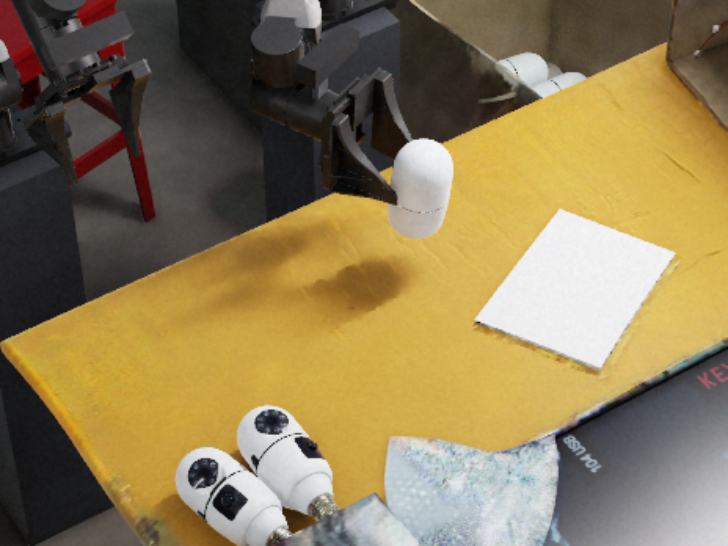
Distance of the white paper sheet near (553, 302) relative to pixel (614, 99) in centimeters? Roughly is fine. 38cm.
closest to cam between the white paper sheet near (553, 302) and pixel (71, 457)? The white paper sheet near (553, 302).
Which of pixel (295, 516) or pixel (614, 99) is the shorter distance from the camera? Pixel (295, 516).
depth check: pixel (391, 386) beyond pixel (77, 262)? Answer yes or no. No.
